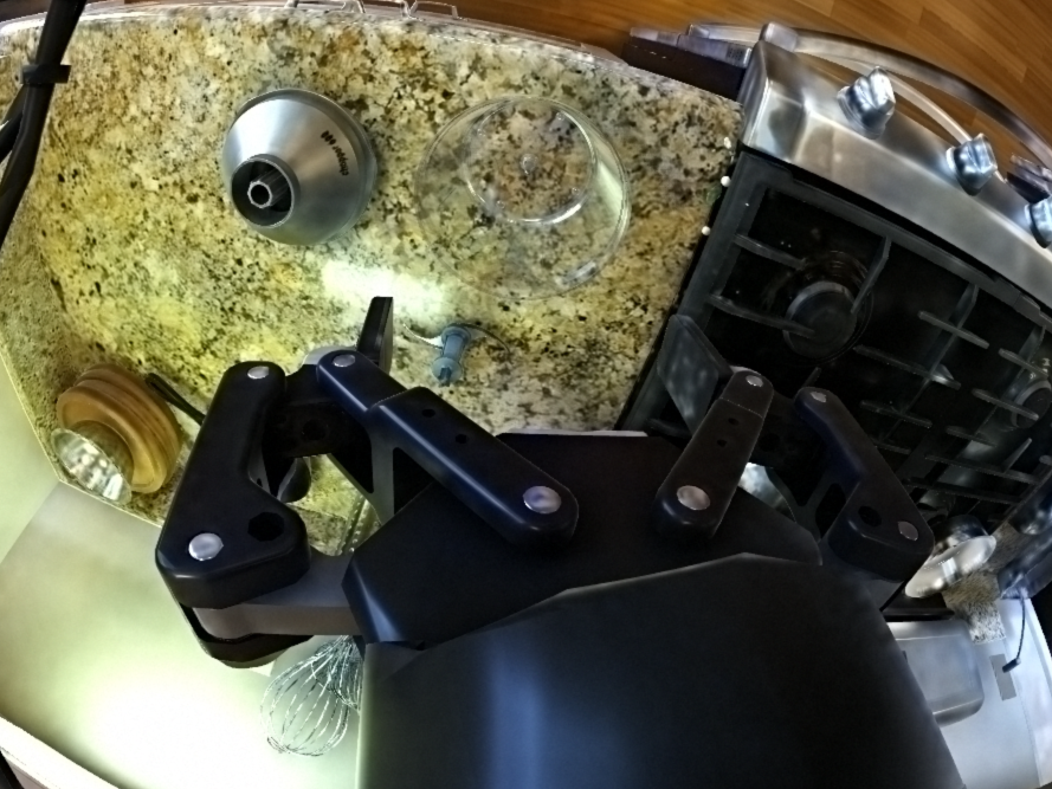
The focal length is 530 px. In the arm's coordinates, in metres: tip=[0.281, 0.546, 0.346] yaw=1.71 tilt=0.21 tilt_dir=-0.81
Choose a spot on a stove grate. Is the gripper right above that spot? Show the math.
Stove grate: at (694, 304)
Going straight down, the gripper lands at: (546, 136)
Gap right in the image ≈ 0.148 m
Gap up in the image ≈ -0.116 m
Image right, in the arm's axes = (cos(yaw), sin(yaw)) = (cos(1.71), sin(1.71)) = (-0.139, 0.990)
Image up, in the arm's axes = (-sin(yaw), cos(yaw)) = (-0.990, -0.139)
Move = gap right × image right + gap up × image up = 0.148 × (-0.139, 0.990) + (-0.116) × (-0.990, -0.139) = (0.094, 0.163) m
Goal = tip + move = (0.281, 0.546) + (0.094, 0.163) = (0.375, 0.709) m
Length of the move = √(0.094² + 0.163²) = 0.188 m
Lined up (within 0.02 m)? 0.188 ≥ 0.02, so no
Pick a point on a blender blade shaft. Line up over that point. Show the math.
Blender blade shaft: at (449, 363)
Going straight down, the gripper lands at: (546, 136)
Gap right in the image ≈ -0.053 m
Gap up in the image ≈ -0.190 m
Image right, in the arm's axes = (cos(yaw), sin(yaw)) = (cos(1.71), sin(1.71)) = (-0.139, 0.990)
Image up, in the arm's axes = (-sin(yaw), cos(yaw)) = (-0.990, -0.139)
Move = gap right × image right + gap up × image up = -0.053 × (-0.139, 0.990) + (-0.190) × (-0.990, -0.139) = (0.195, -0.026) m
Goal = tip + move = (0.281, 0.546) + (0.195, -0.026) = (0.476, 0.520) m
Length of the move = √(0.195² + (-0.026)²) = 0.197 m
Lined up already (within 0.02 m)? 0.197 ≥ 0.02, so no
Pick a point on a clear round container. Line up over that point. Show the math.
Clear round container: at (515, 181)
Going straight down, the gripper lands at: (546, 136)
Gap right in the image ≈ -0.020 m
Gap up in the image ≈ -0.041 m
Image right, in the arm's axes = (cos(yaw), sin(yaw)) = (cos(1.71), sin(1.71)) = (-0.139, 0.990)
Image up, in the arm's axes = (-sin(yaw), cos(yaw)) = (-0.990, -0.139)
Move = gap right × image right + gap up × image up = -0.020 × (-0.139, 0.990) + (-0.041) × (-0.990, -0.139) = (0.043, -0.014) m
Goal = tip + move = (0.281, 0.546) + (0.043, -0.014) = (0.324, 0.532) m
Length of the move = √(0.043² + (-0.014)²) = 0.045 m
Lined up already (within 0.02 m)? 0.045 ≥ 0.02, so no
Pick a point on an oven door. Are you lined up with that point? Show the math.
Oven door: at (806, 37)
Going straight down, the gripper lands at: (546, 136)
Gap right in the image ≈ 0.220 m
Gap up in the image ≈ 0.132 m
Image right, in the arm's axes = (cos(yaw), sin(yaw)) = (cos(1.71), sin(1.71)) = (-0.139, 0.990)
Image up, in the arm's axes = (-sin(yaw), cos(yaw)) = (-0.990, -0.139)
Move = gap right × image right + gap up × image up = 0.220 × (-0.139, 0.990) + 0.132 × (-0.990, -0.139) = (-0.161, 0.199) m
Goal = tip + move = (0.281, 0.546) + (-0.161, 0.199) = (0.120, 0.745) m
Length of the move = √((-0.161)² + 0.199²) = 0.256 m
Lined up (within 0.02 m)? 0.256 ≥ 0.02, so no
